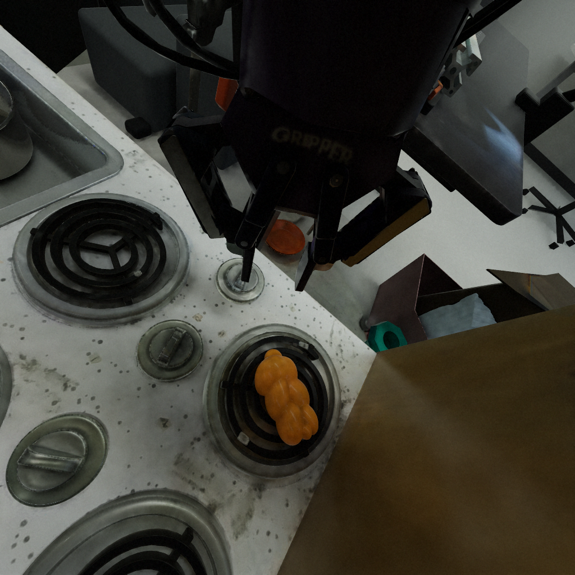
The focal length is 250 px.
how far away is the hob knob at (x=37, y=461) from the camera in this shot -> 152 millimetres
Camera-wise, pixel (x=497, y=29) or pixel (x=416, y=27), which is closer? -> Pixel (x=416, y=27)
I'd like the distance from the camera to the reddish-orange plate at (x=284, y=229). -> 1046 millimetres
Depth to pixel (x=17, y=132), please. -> 270 millimetres
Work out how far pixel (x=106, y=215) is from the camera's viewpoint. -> 234 millimetres
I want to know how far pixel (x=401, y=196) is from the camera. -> 124 millimetres
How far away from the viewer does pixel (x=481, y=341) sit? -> 189 millimetres
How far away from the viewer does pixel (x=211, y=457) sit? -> 202 millimetres
